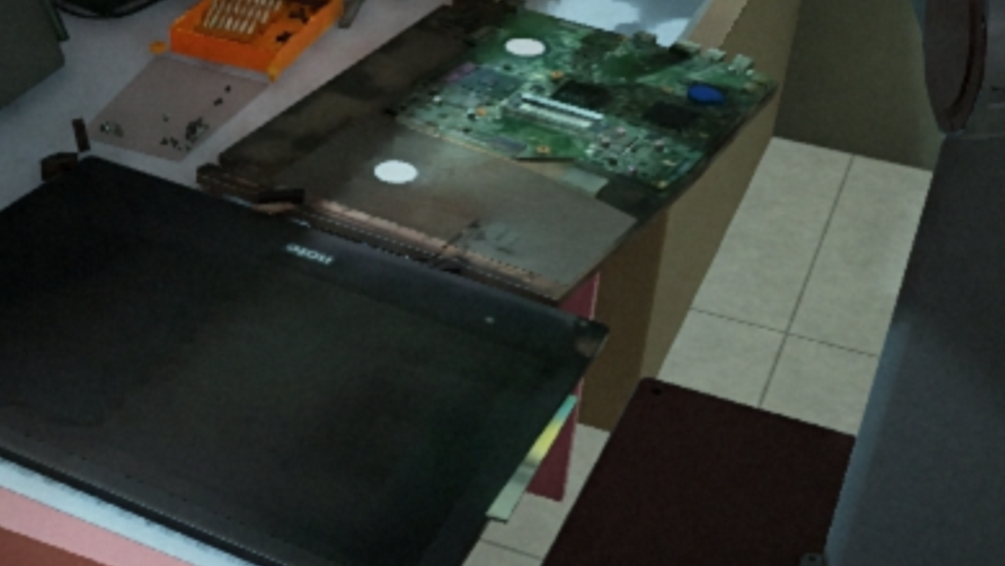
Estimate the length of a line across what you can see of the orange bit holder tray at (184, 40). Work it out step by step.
Real size ~ 9.9 cm
Edge pixels: (186, 10), (316, 38)
Size in the image = sqrt((316 - 186)**2 + (38 - 10)**2) = 133 px
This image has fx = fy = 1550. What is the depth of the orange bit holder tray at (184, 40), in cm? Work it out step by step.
Distance = focal length * real size / size in the image = 1550 * 9.9 / 133 = 115.4 cm
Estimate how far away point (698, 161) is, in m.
1.013
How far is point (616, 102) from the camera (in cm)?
107.6
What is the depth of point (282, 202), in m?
0.947
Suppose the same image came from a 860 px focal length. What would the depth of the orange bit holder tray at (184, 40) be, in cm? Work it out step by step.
Distance = focal length * real size / size in the image = 860 * 9.9 / 133 = 64.0 cm
